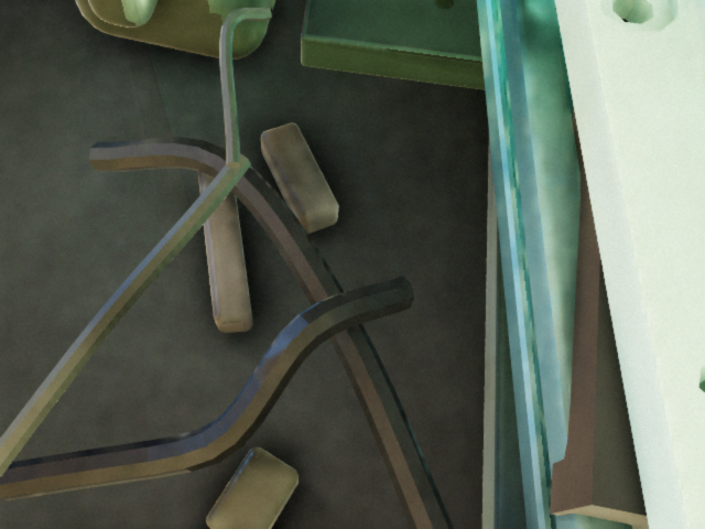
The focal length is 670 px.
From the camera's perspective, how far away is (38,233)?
0.18 m

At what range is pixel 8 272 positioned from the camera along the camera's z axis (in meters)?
0.17

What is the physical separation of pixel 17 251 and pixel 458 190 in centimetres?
11.9

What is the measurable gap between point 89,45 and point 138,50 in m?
0.01

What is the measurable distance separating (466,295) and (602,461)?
74mm

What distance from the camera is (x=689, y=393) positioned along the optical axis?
0.10 metres

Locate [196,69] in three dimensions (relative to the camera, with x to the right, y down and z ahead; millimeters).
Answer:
(-46, -58, 201)

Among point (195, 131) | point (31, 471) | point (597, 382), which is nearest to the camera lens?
point (597, 382)

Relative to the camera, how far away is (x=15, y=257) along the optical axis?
17.3cm

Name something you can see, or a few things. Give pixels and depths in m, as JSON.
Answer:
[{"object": "rounded rectangular block", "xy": [241, 497], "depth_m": 0.143}]

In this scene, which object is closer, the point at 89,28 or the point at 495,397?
the point at 495,397

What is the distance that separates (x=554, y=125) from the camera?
0.15m

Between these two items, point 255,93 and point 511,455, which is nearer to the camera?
point 511,455

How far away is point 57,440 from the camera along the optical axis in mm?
156

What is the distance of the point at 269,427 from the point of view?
0.16 metres

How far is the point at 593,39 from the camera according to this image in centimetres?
13.1

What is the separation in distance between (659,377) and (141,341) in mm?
117

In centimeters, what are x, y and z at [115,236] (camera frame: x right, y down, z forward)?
(-6.2, -0.7, 17.7)
